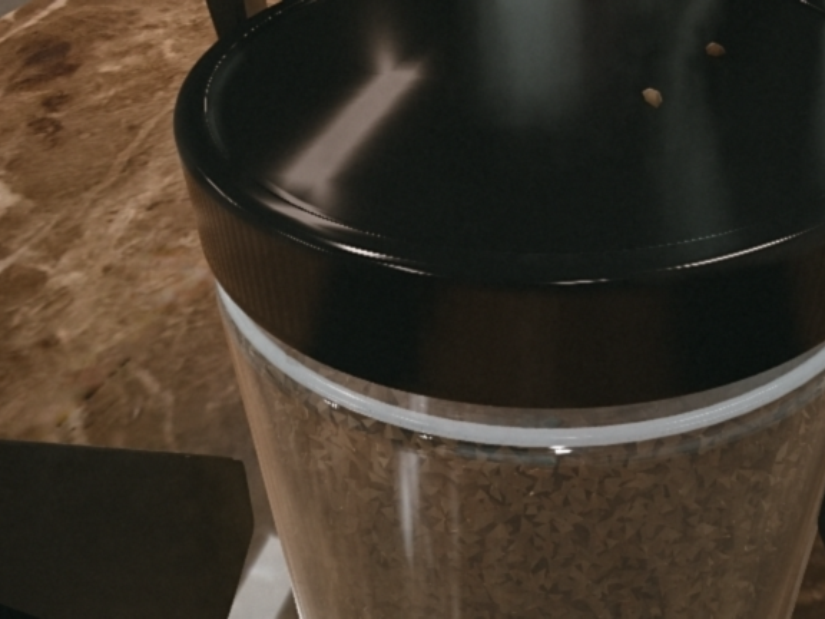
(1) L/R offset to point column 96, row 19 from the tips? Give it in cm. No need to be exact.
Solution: 16 centimeters left.
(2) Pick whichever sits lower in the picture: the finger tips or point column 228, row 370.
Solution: The finger tips.
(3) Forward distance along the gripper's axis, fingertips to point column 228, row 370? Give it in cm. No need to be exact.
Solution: 8 centimeters.
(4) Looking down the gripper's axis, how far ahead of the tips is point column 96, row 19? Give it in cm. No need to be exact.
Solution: 29 centimeters.
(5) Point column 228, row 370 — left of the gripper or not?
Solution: Yes.
